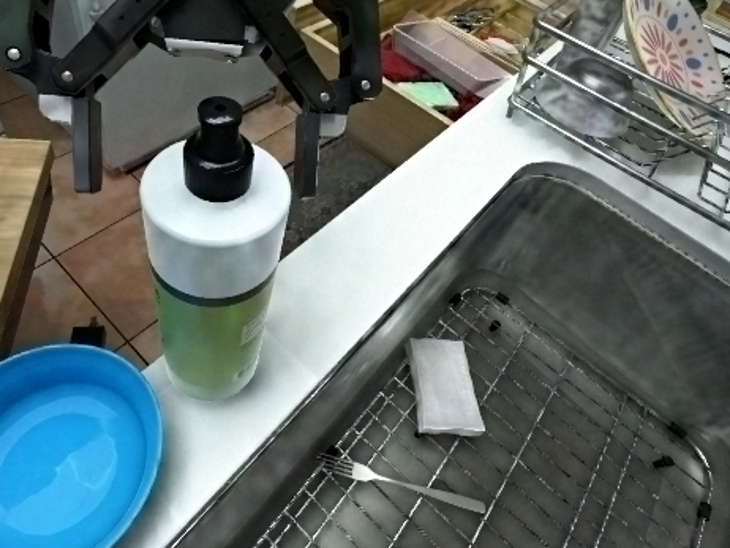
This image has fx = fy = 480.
Q1. Which is farther from the spot the photo was taken from, the green white bottle at pixel (x=203, y=267) or the blue bowl at pixel (x=26, y=526)?
A1. The blue bowl.

Q2. Between the blue bowl at pixel (x=26, y=526) and the point at (x=509, y=521), what's the distance (mm)?
A2. Approx. 484 millimeters.

Q3. Do you think the point at (x=136, y=274) or the point at (x=264, y=207) is closer to the camera?
A3. The point at (x=264, y=207).

Q4. How far is the point at (x=694, y=310) located from the green white bottle at pixel (x=203, y=267) (mm)?
A4. Approx. 579 millimeters.

